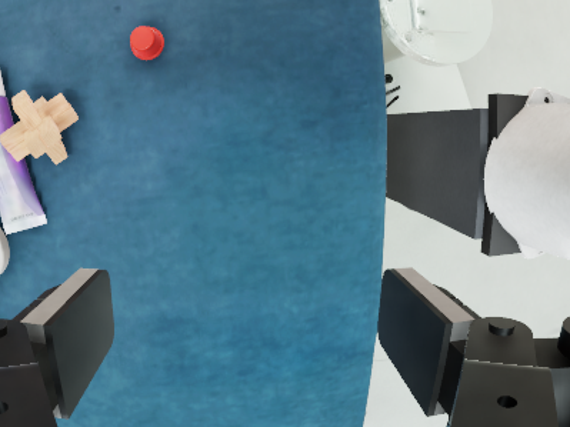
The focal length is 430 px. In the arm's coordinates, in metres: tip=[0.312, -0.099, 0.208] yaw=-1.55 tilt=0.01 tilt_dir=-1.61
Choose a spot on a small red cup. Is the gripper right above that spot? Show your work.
Small red cup: pixel (142, 40)
Where the gripper would land: (237, 176)
Error right in the image ~ -0.085 m
Error up in the image ~ 0.123 m
Image right, in the arm's axes = (cos(yaw), sin(yaw)) = (cos(-1.55), sin(-1.55)) = (0.021, -1.000)
Image up, in the arm's axes = (-sin(yaw), cos(yaw)) = (1.000, 0.021)
Move = error right * image right + error up * image up = -0.085 * (0.021, -1.000) + 0.123 * (1.000, 0.021) = (0.121, 0.088) m
Target = tip + move = (0.312, -0.099) + (0.121, 0.088) = (0.433, -0.011) m
Distance to move = sqrt(0.121**2 + 0.088**2) = 0.150 m
Lined up (within 0.02 m)? 0.150 >= 0.02, so no
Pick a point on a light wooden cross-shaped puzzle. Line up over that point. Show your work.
Light wooden cross-shaped puzzle: pixel (35, 136)
Where the gripper would land: (237, 176)
Error right in the image ~ -0.172 m
Error up in the image ~ 0.040 m
Image right, in the arm's axes = (cos(yaw), sin(yaw)) = (cos(-1.55), sin(-1.55)) = (0.021, -1.000)
Image up, in the arm's axes = (-sin(yaw), cos(yaw)) = (1.000, 0.021)
Move = error right * image right + error up * image up = -0.172 * (0.021, -1.000) + 0.040 * (1.000, 0.021) = (0.036, 0.173) m
Target = tip + move = (0.312, -0.099) + (0.036, 0.173) = (0.348, 0.074) m
Distance to move = sqrt(0.036**2 + 0.173**2) = 0.177 m
Lined up before moving (within 0.02 m)? 0.177 >= 0.02, so no
